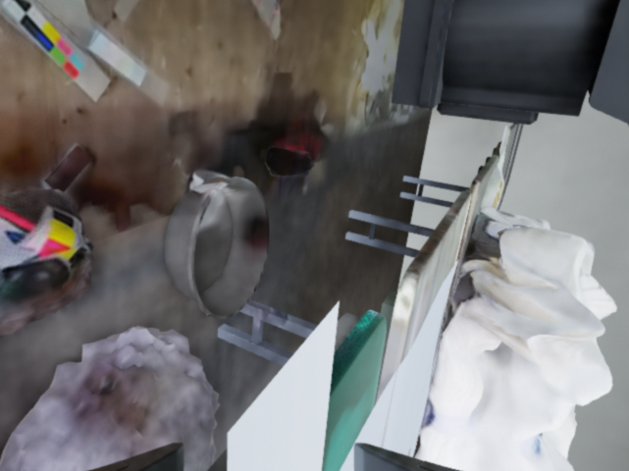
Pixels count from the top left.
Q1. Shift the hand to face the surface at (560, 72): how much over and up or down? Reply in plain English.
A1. 11.4 centimetres right and 14.2 centimetres up in the gripper frame.

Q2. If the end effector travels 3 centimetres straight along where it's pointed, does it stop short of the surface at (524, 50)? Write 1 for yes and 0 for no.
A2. 0

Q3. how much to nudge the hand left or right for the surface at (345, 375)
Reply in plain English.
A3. 5.1 centimetres right, more or less.

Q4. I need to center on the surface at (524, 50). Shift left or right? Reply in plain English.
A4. Right, I think.

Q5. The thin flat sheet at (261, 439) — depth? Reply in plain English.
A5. Depth: 17.1 centimetres.

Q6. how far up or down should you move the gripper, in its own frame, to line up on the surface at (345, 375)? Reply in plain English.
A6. The up/down move of the end effector in its own frame that lines it up with the surface at (345, 375) is 1.4 centimetres down.

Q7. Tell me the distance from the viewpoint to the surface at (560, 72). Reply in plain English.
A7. The surface at (560, 72) sits about 17.5 centimetres away.

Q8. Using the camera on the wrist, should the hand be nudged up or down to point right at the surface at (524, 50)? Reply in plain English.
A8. Needs to go up.

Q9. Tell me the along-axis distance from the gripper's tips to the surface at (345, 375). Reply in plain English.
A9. 11.2 centimetres or so.

